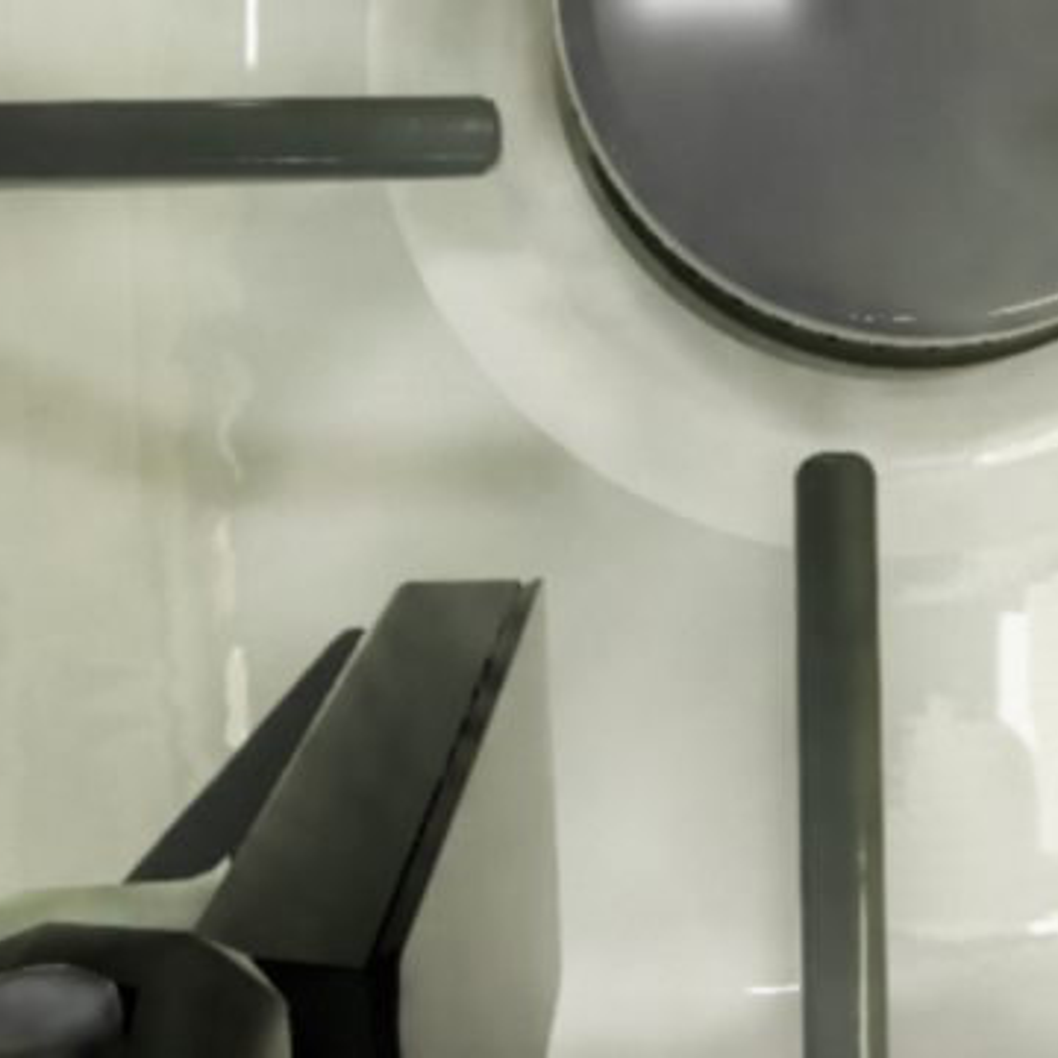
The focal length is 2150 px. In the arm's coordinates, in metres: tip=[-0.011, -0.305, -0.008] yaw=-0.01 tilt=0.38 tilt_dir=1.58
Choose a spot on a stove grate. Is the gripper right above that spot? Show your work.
Stove grate: at (133, 130)
Where the gripper would land: (819, 747)
Offset right in the image ≈ -0.050 m
Offset up in the image ≈ 0.045 m
Image right, in the arm's axes = (cos(yaw), sin(yaw)) = (cos(-0.01), sin(-0.01)) = (1.000, -0.010)
Image up, in the arm's axes = (-sin(yaw), cos(yaw)) = (0.010, 1.000)
Move = offset right × image right + offset up × image up = -0.050 × (1.000, -0.010) + 0.045 × (0.010, 1.000) = (-0.050, 0.045) m
New position = tip + move = (-0.011, -0.305) + (-0.050, 0.045) = (-0.061, -0.260) m
Length of the move = √((-0.050)² + 0.045²) = 0.067 m
Lined up (within 0.02 m)? 0.067 ≥ 0.02, so no
